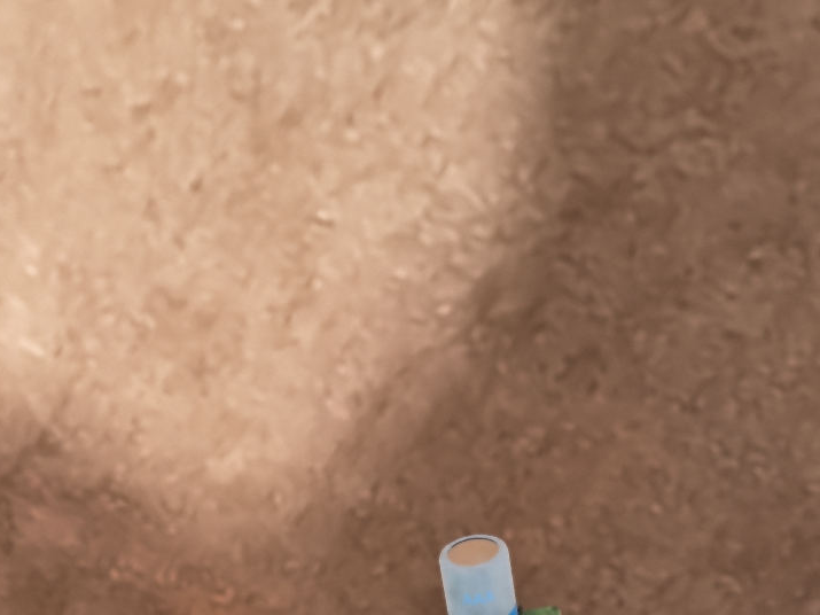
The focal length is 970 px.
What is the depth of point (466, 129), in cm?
18.2
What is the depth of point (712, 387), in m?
0.198
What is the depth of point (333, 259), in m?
0.188
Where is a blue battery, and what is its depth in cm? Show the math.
Location: (469, 582)
Edge pixels: (442, 582), (511, 572)
Size in the image = √((511 - 442)² + (582 - 572)²) = 70 px
True size ≈ 1.0 cm
Depth = focal length × true size / size in the image = 970 × 1.0 / 70 = 13.9 cm
